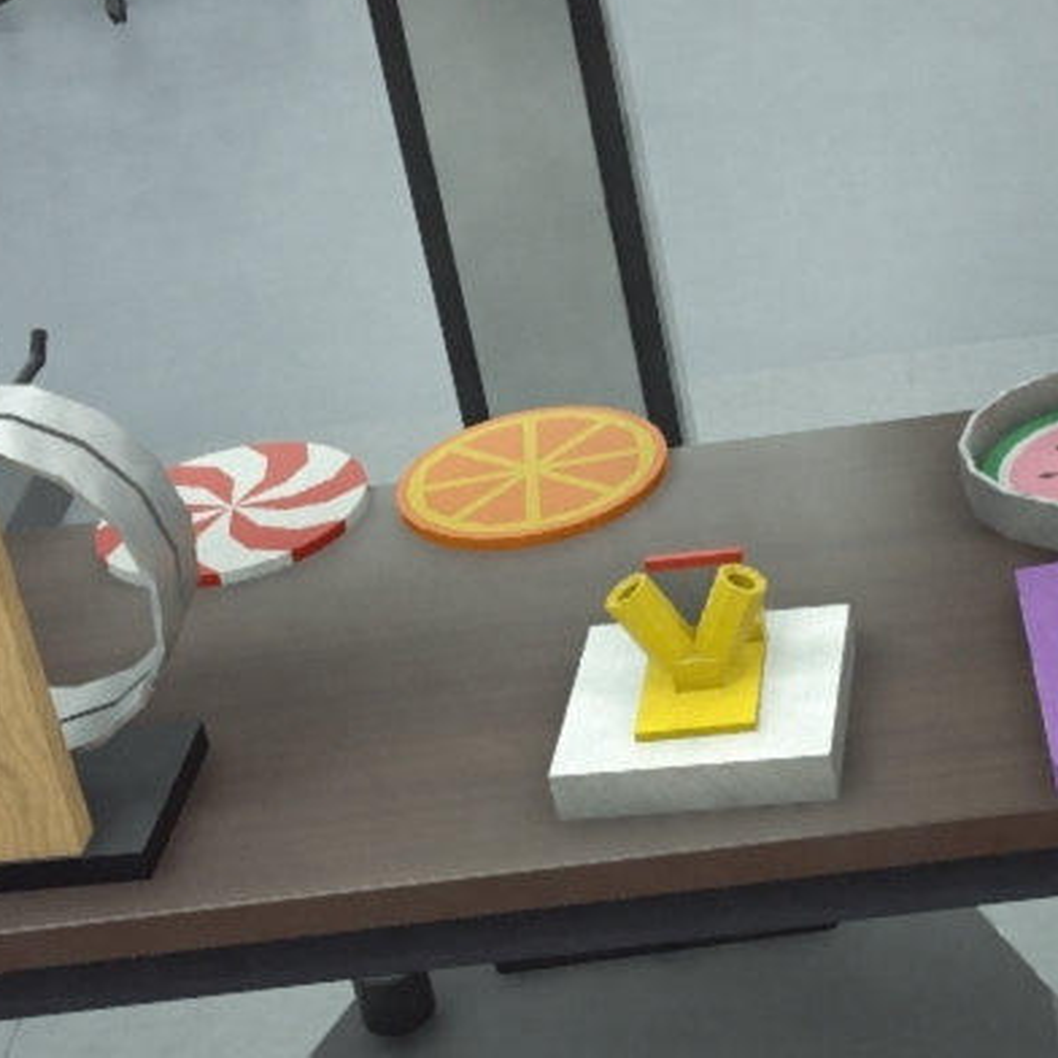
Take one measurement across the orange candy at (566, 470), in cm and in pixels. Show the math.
Physical span ≈ 13.1 cm
Endpoints: (397, 505), (666, 451)
Apparent span = √((666 - 397)² + (505 - 451)²) = 274 px
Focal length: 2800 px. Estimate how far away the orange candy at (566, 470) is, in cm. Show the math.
Depth = focal length · physical span / apparent span = 2800 · 13.1 / 274 = 133.9 cm
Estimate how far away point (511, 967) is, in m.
1.999
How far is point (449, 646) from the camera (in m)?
1.223
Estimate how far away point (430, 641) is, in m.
1.230
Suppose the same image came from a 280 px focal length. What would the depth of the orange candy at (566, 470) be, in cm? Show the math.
Depth = focal length · physical span / apparent span = 280 · 13.1 / 274 = 13.4 cm
